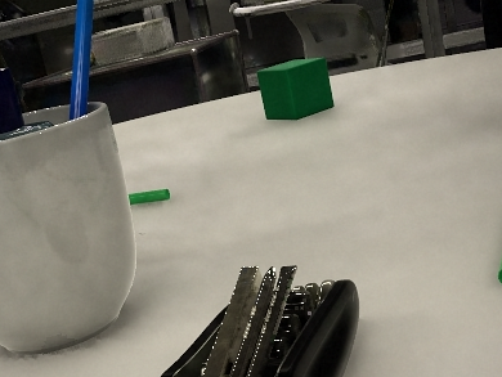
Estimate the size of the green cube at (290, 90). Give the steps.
Physical size: about 6.7 cm
Edge pixels: (261, 96), (329, 83)
Size in pixels = sqrt((329 - 261)^2 + (96 - 83)^2) = 69 px
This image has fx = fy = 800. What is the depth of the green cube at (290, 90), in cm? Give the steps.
Depth = focal length * physical size / size in pixels = 800 * 6.7 / 69 = 77.7 cm
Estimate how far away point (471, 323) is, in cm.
29.2
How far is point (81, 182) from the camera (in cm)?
32.7
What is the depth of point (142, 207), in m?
0.568
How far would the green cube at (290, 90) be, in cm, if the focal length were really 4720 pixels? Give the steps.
Depth = focal length * physical size / size in pixels = 4720 * 6.7 / 69 = 458.3 cm
